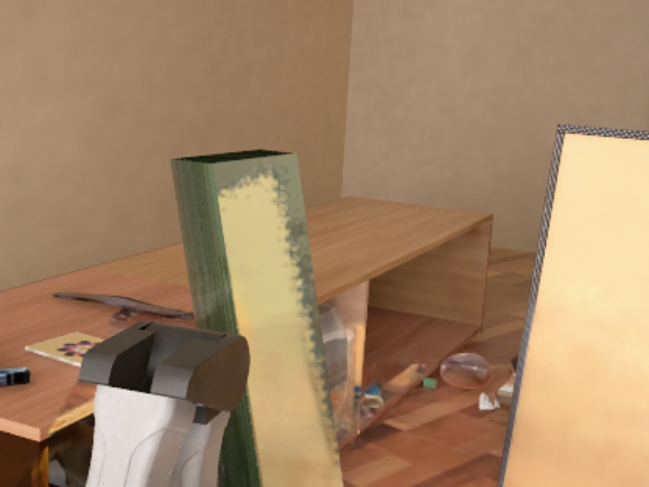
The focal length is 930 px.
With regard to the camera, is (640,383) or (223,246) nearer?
(223,246)

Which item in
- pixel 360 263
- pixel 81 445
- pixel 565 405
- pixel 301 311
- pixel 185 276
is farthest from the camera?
pixel 360 263

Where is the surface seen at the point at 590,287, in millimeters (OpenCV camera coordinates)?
(435, 71, 1540)

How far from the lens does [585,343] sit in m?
1.537

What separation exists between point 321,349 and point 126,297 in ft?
1.036

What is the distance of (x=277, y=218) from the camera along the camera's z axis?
51.48 inches

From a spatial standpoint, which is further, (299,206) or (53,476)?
(53,476)

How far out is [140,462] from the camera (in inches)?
26.35

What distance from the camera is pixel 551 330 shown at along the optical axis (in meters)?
1.565

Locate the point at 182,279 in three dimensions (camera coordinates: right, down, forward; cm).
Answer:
(-24.8, 6.3, 162.8)

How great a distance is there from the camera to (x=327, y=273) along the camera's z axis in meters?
1.743

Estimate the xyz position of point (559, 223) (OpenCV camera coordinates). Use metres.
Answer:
(0.392, -0.034, 1.571)

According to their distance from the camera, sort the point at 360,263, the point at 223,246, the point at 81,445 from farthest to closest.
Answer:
the point at 360,263 > the point at 81,445 > the point at 223,246

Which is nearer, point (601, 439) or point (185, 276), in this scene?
point (601, 439)

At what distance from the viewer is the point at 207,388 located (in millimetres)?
705

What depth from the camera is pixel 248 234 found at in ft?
4.065

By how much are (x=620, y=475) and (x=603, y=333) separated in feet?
0.738

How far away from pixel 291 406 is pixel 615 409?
55.3 centimetres

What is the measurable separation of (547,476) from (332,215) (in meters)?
1.014

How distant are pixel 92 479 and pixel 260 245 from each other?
61.9cm

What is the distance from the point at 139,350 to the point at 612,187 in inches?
40.47

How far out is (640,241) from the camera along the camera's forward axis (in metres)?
1.508

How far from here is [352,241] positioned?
80.95 inches
